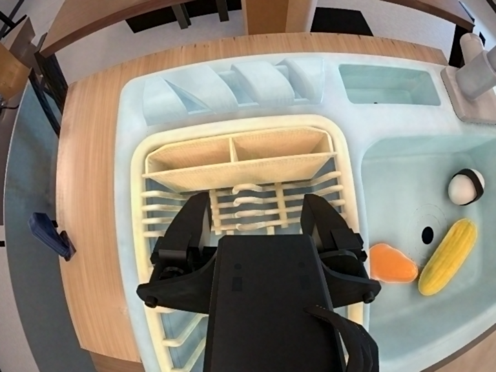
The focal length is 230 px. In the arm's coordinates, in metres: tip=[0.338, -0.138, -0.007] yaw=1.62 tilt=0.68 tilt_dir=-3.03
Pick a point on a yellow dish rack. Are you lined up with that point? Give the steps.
Yellow dish rack: at (285, 154)
Where the gripper would land if it went straight down: (257, 209)
Error right in the picture ≈ 0.020 m
Error up in the picture ≈ 0.037 m
Picture right, in the arm's axes = (cos(yaw), sin(yaw)) = (cos(1.62), sin(1.62)) = (-0.049, 0.999)
Picture up, in the arm's axes = (-sin(yaw), cos(yaw)) = (-0.999, -0.049)
Move = error right × picture right + error up × picture up = 0.020 × (-0.049, 0.999) + 0.037 × (-0.999, -0.049) = (-0.038, 0.018) m
New position = tip + move = (0.338, -0.138) + (-0.038, 0.018) = (0.300, -0.120) m
Length of the move = √((-0.038)² + 0.018²) = 0.042 m
Lined up (within 0.02 m)? 0.042 ≥ 0.02, so no
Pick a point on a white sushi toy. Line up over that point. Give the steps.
White sushi toy: at (461, 188)
Where the gripper would land if it went straight down: (257, 209)
Error right in the picture ≈ 0.199 m
Error up in the picture ≈ 0.011 m
Picture right, in the arm's axes = (cos(yaw), sin(yaw)) = (cos(1.62), sin(1.62)) = (-0.049, 0.999)
Picture up, in the arm's axes = (-sin(yaw), cos(yaw)) = (-0.999, -0.049)
Move = error right × picture right + error up × picture up = 0.199 × (-0.049, 0.999) + 0.011 × (-0.999, -0.049) = (-0.021, 0.198) m
New position = tip + move = (0.338, -0.138) + (-0.021, 0.198) = (0.317, 0.060) m
Length of the move = √((-0.021)² + 0.198²) = 0.199 m
Lined up before moving (within 0.02 m)? 0.199 ≥ 0.02, so no
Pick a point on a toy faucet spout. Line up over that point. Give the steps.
Toy faucet spout: at (476, 75)
Where the gripper would land if it went straight down: (257, 209)
Error right in the picture ≈ 0.177 m
Error up in the picture ≈ 0.093 m
Picture right, in the arm's axes = (cos(yaw), sin(yaw)) = (cos(1.62), sin(1.62)) = (-0.049, 0.999)
Picture up, in the arm's axes = (-sin(yaw), cos(yaw)) = (-0.999, -0.049)
Move = error right × picture right + error up × picture up = 0.177 × (-0.049, 0.999) + 0.093 × (-0.999, -0.049) = (-0.102, 0.172) m
New position = tip + move = (0.338, -0.138) + (-0.102, 0.172) = (0.236, 0.034) m
Length of the move = √((-0.102)² + 0.172²) = 0.200 m
Lined up before moving (within 0.02 m)? 0.200 ≥ 0.02, so no
